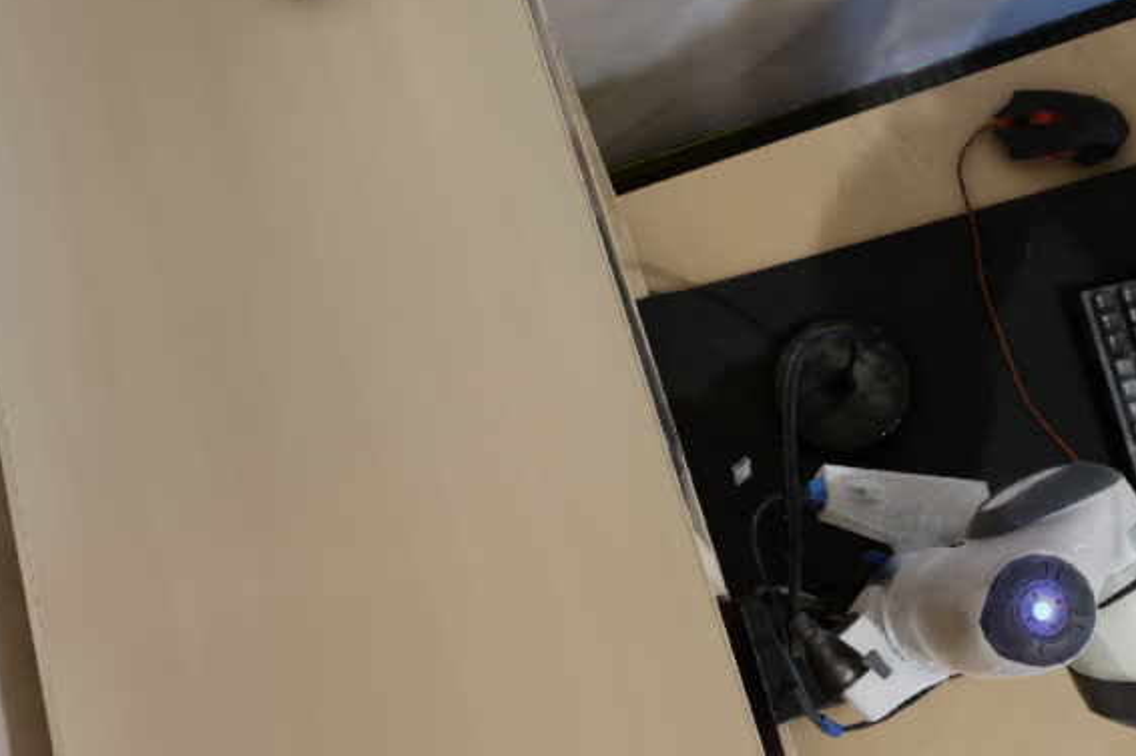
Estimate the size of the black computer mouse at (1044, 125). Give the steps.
Physical size ≈ 11.8 cm
Endpoints: (995, 121), (1127, 134)
Size in pixels = √((1127 − 995)² + (134 − 121)²) = 133 px
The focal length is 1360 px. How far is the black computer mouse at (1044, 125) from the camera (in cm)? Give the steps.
Depth = focal length × physical size / size in pixels = 1360 × 11.8 / 133 = 120.7 cm
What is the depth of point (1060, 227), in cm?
126.0
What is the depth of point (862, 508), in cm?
100.6
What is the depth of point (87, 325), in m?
0.551
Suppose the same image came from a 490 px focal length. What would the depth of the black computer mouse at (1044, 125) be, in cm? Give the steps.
Depth = focal length × physical size / size in pixels = 490 × 11.8 / 133 = 43.5 cm
